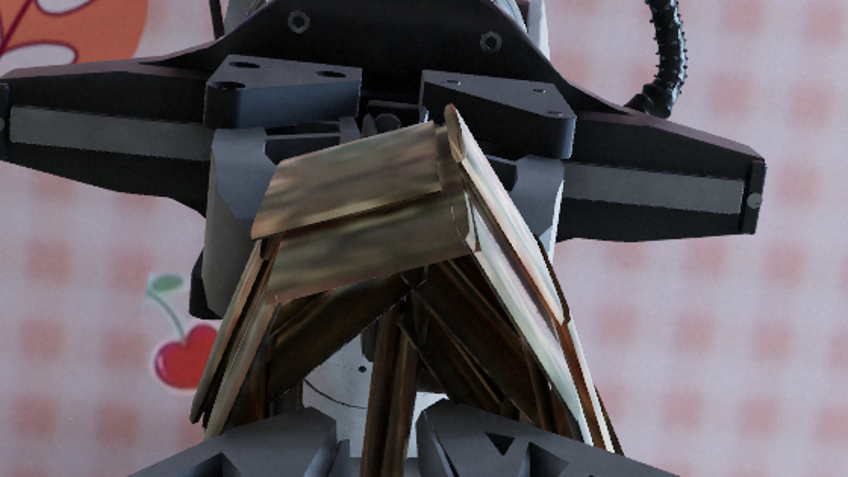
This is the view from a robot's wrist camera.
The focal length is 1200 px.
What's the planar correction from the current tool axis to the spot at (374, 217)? left 0.1 centimeters and up 2.2 centimeters
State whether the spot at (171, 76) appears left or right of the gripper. left
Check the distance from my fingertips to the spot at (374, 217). 2.3 centimeters
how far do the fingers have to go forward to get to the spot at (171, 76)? 11.5 centimeters
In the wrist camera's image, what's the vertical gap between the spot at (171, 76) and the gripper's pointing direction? up 1.7 centimeters
